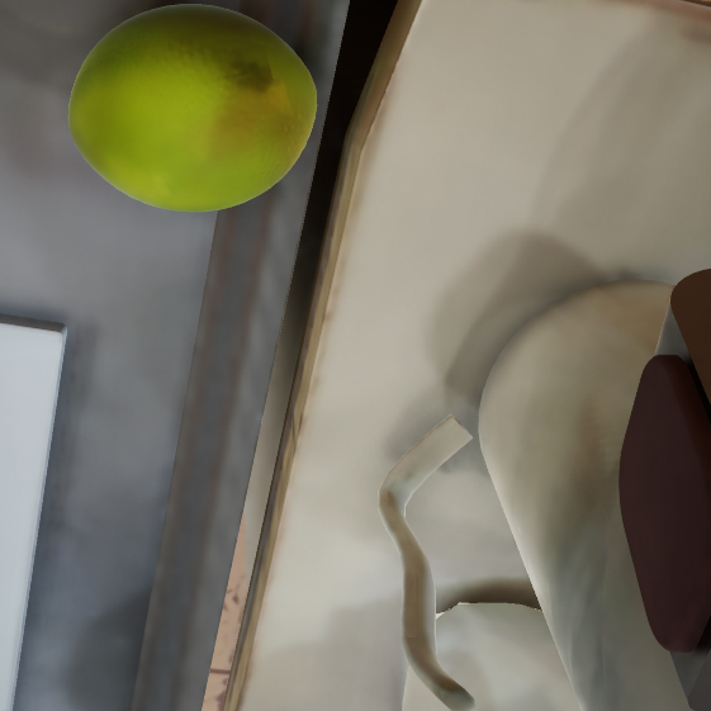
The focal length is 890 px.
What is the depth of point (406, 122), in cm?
28.9
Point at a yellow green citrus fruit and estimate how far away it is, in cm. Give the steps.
Location: (172, 134)
Edges: (87, 55), (296, 160)
Size in the image = sqrt((296 - 87)^2 + (160 - 55)^2) = 234 px
True size ≈ 6.6 cm
Distance from the camera = focal length * true size / size in the image = 890 * 6.6 / 234 = 25.1 cm
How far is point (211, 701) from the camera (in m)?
1.482
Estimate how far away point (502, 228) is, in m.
0.305
